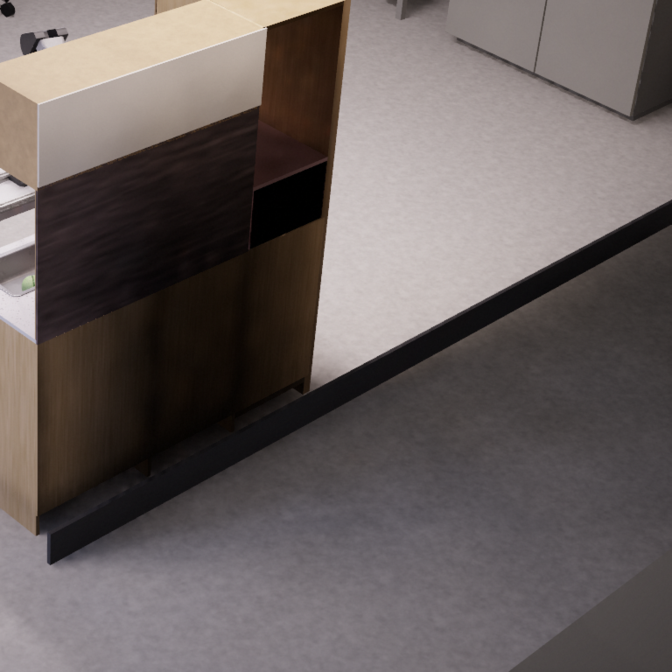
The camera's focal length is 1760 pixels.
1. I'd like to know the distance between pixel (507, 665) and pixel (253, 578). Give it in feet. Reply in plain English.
approx 2.2 ft
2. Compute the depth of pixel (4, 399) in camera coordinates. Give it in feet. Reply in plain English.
Roughly 14.3 ft from the viewpoint.
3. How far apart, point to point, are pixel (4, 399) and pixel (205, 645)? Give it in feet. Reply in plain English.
My estimate is 2.6 ft.
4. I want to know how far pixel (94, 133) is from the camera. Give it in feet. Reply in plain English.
It's 13.0 ft away.
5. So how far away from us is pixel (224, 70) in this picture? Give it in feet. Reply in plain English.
13.8 ft or so.
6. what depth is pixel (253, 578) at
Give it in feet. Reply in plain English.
I'd estimate 14.6 ft.
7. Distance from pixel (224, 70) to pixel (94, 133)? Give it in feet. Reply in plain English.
Straight line: 1.3 ft.
